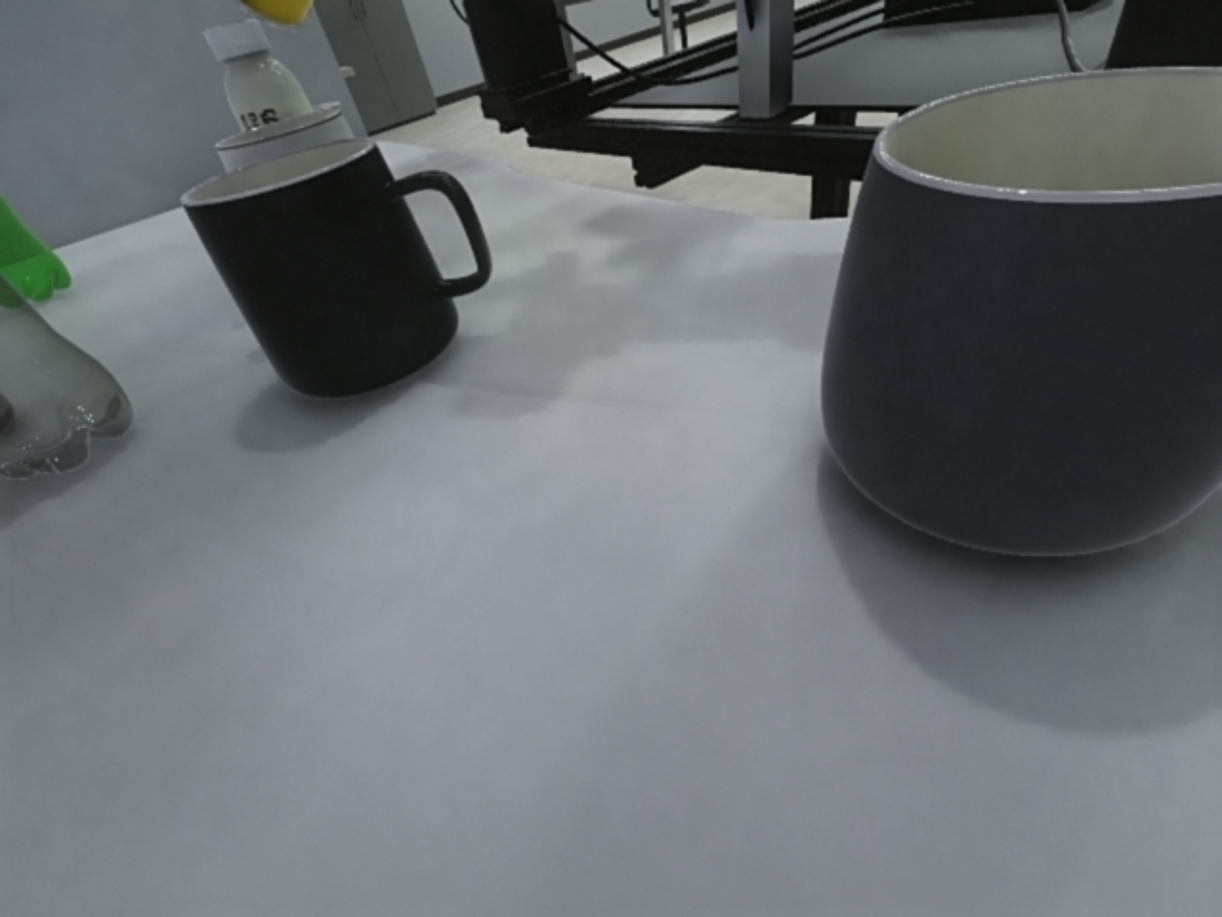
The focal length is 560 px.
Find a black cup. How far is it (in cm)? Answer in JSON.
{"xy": [272, 220], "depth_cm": 21.3}
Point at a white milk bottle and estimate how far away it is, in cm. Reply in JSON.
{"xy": [256, 79], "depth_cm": 41.3}
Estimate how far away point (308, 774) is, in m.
0.132
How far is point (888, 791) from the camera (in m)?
0.108
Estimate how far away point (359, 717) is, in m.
0.141
